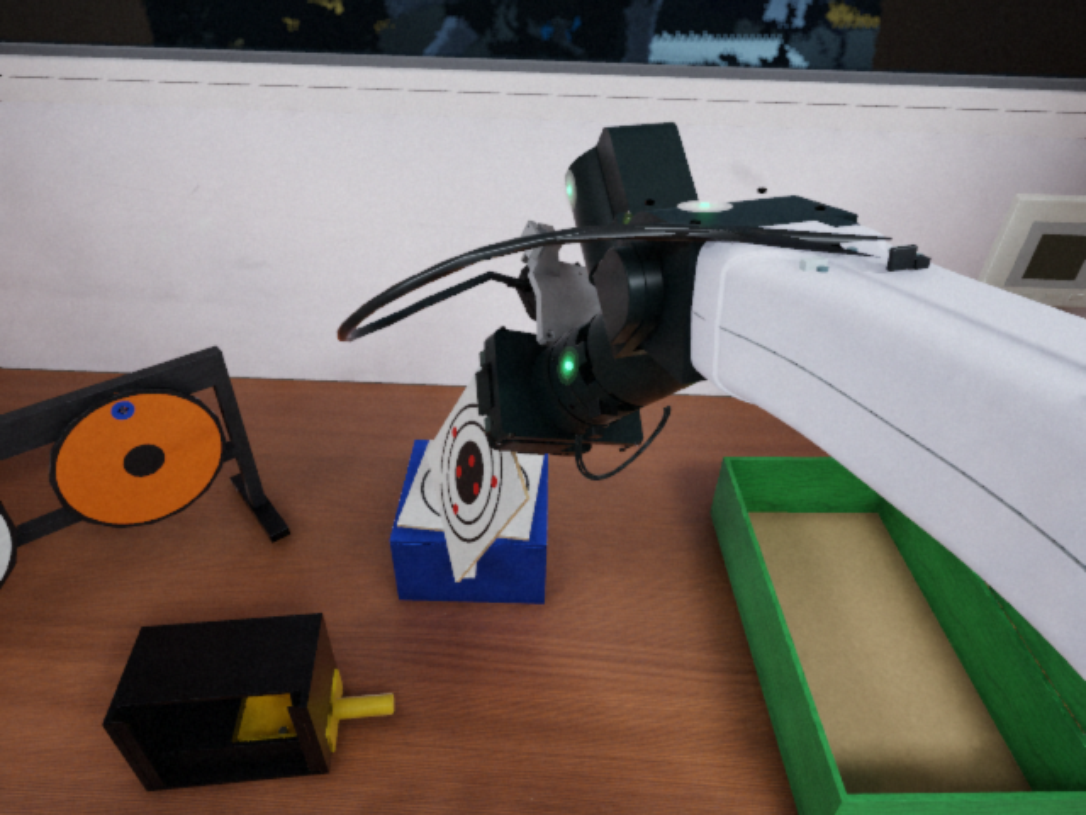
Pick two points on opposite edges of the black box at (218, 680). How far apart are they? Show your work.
Actual size ≈ 12.4 cm
Edges: (214, 621), (226, 784)
Size in pixels = √((226 - 214)² + (784 - 621)²) = 163 px
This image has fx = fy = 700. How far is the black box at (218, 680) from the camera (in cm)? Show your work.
Distance from the camera = focal length × actual size / size in pixels = 700 × 12.4 / 163 = 53.3 cm
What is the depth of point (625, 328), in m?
0.275
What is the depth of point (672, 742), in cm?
56.7
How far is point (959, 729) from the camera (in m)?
0.577
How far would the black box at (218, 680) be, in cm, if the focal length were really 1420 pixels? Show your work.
Distance from the camera = focal length × actual size / size in pixels = 1420 × 12.4 / 163 = 108.0 cm
